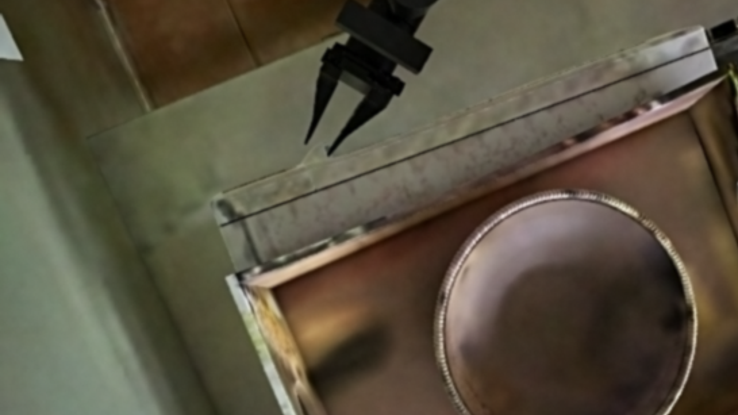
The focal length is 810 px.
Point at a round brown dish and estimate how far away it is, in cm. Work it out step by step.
Pixel: (537, 375)
Endpoints: (434, 328), (696, 328)
Size in pixels = 696 - 434 = 262 px
Actual size ~ 24.8 cm
Distance = focal length * actual size / size in pixels = 810 * 24.8 / 262 = 76.7 cm
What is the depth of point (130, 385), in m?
0.69
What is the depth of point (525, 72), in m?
1.10
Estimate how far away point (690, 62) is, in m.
0.82
